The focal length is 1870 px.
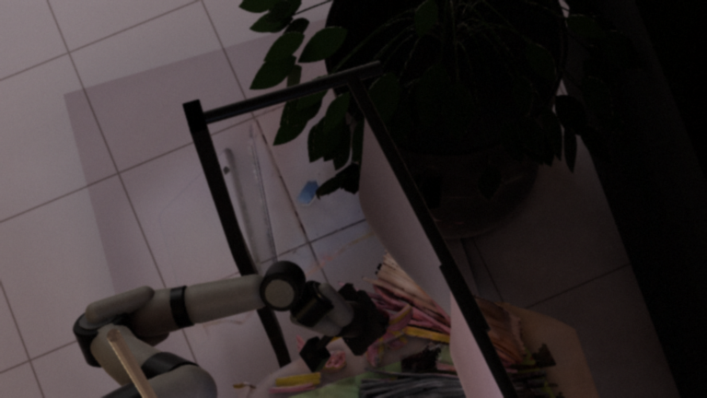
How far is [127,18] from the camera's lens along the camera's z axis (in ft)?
12.75

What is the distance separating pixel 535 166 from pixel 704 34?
0.64m

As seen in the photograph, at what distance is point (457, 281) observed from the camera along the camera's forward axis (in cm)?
235.7

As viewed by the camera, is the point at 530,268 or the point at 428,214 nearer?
the point at 428,214

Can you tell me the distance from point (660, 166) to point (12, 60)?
1.44 metres

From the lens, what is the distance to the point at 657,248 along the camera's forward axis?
3.35m

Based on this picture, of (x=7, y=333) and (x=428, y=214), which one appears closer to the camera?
(x=428, y=214)

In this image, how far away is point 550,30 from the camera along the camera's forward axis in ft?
10.69

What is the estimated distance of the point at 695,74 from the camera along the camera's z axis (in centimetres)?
291.9

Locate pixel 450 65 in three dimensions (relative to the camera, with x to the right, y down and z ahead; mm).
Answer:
(169, -231, 3244)

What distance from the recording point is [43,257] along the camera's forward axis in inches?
145.87

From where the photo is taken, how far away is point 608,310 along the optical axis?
3.60 metres

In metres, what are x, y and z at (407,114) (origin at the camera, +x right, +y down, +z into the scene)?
(0.086, -0.135, 2.986)

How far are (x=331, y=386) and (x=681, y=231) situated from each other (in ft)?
2.09

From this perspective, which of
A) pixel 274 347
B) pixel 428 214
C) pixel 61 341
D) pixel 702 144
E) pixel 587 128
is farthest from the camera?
pixel 61 341

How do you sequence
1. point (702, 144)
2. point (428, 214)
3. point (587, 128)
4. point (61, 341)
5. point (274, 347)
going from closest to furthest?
1. point (428, 214)
2. point (702, 144)
3. point (587, 128)
4. point (274, 347)
5. point (61, 341)

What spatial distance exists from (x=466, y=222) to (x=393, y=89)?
637mm

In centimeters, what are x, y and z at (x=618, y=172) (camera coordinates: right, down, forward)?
(49.6, -4.9, 349.8)

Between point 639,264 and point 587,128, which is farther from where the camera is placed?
point 639,264

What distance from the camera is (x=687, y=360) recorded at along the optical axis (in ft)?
11.08

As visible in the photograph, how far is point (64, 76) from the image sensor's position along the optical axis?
3.85 metres

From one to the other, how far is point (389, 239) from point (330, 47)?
0.43 metres

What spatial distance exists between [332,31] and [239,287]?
0.47 metres
